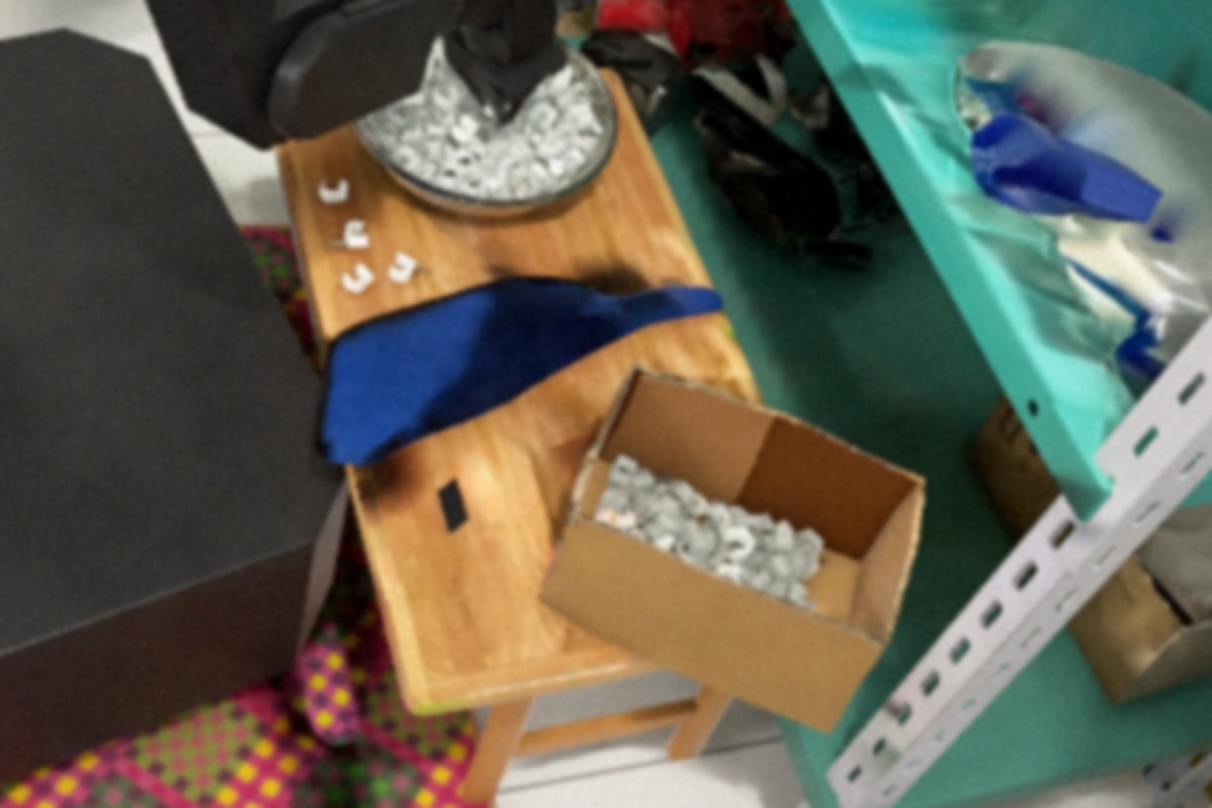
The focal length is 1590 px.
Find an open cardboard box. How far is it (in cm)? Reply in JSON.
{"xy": [869, 547], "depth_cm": 120.1}
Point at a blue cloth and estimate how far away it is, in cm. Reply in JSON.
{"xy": [487, 357], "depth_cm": 127.6}
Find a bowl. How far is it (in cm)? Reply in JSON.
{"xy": [604, 101], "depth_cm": 144.6}
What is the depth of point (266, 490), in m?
1.226
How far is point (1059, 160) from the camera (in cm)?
97.7
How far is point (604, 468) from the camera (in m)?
1.230
